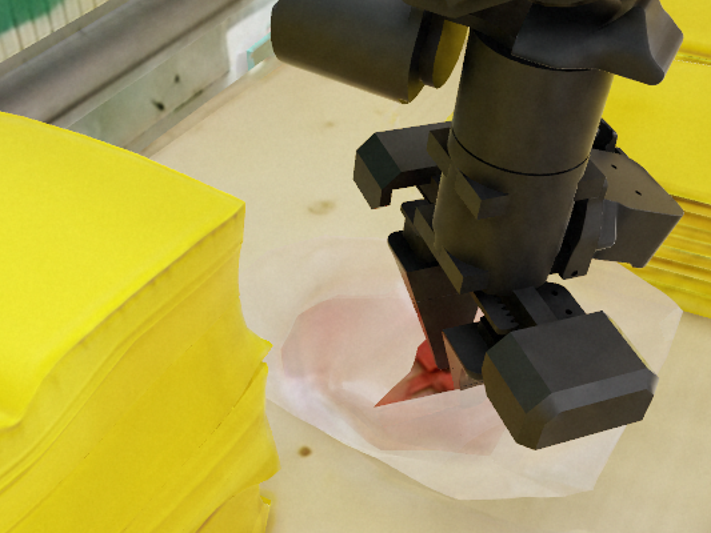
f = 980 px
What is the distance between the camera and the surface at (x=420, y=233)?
The surface at (x=420, y=233) sits about 43.9 centimetres away.
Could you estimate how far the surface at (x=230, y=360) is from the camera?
That's 37.7 centimetres.
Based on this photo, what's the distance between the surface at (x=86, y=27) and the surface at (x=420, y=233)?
Approximately 43.7 centimetres.
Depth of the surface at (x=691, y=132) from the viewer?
About 56.1 centimetres.
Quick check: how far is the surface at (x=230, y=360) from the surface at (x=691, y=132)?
Approximately 32.3 centimetres.
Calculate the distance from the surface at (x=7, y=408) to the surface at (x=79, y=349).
They're about 2.5 centimetres apart.
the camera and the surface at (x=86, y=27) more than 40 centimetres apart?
Yes
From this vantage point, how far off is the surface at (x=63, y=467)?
It's 29.4 centimetres away.
